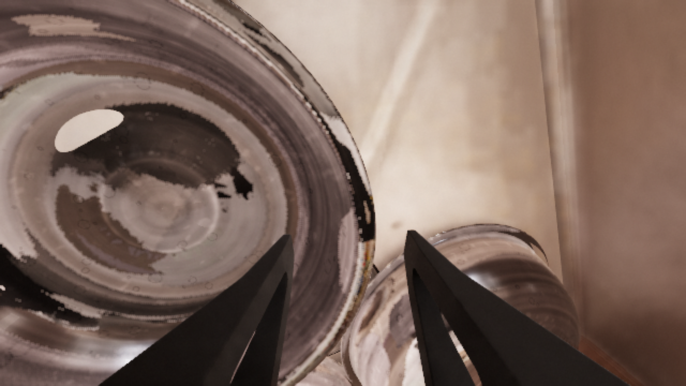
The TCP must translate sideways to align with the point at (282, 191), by 3.8 cm to the left.
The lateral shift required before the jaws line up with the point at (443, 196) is 6.9 cm to the right.
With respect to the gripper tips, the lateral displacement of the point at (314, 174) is 1.7 cm to the left.
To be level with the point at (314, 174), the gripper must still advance 3.9 cm.
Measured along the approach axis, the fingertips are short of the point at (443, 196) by 7.7 cm.
